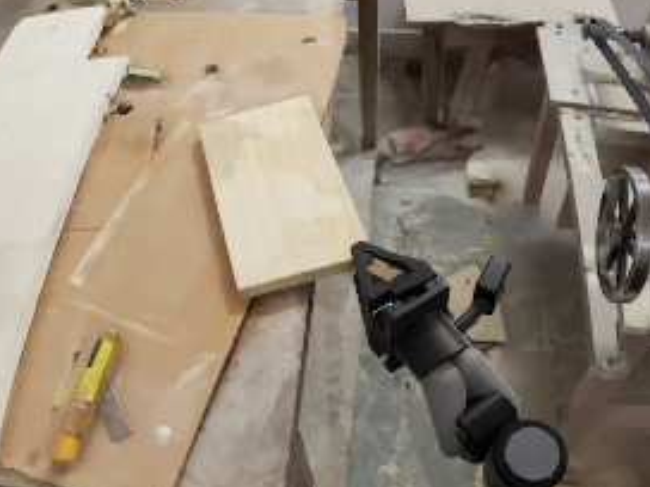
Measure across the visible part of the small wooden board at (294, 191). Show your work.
Actual span ≈ 13.6 cm
Edge pixels: (218, 211), (344, 179)
Span in pixels = √((344 - 218)² + (211 - 179)²) = 130 px
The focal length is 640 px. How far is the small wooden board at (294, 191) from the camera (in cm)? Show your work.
Distance = focal length · actual span / span in pixels = 640 · 13.6 / 130 = 67.0 cm
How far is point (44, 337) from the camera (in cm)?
61.8
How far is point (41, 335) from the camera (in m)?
0.62
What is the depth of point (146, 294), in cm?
63.1
